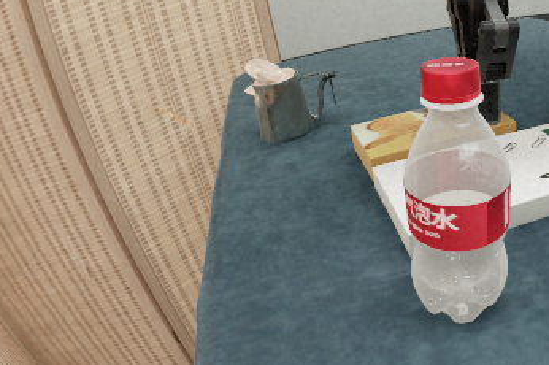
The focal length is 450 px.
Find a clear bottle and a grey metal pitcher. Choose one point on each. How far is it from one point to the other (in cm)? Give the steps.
Clear bottle: at (464, 175), depth ≈ 21.0 cm
Grey metal pitcher: at (278, 113), depth ≈ 53.9 cm
Difference across the image ≈ 16.3 cm
Depth difference = 53.9 - 21.0 = 32.9 cm
Straight-line distance = sqrt(difference across the image^2 + depth difference^2) = sqrt(16.3^2 + 32.9^2) = 36.7 cm
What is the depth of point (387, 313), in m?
0.291
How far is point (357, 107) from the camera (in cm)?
61.6
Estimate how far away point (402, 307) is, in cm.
29.3
